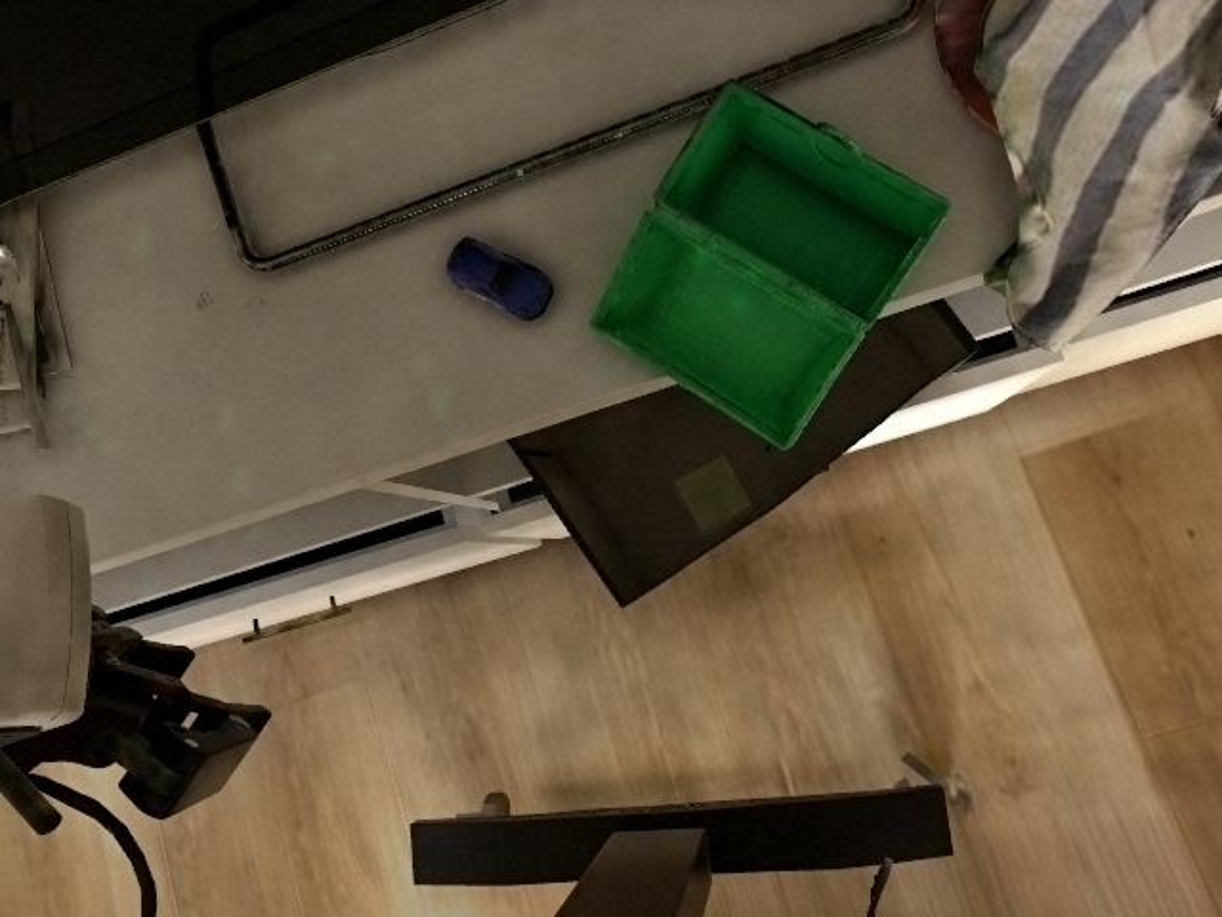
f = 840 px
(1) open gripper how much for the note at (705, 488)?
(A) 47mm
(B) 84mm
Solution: A
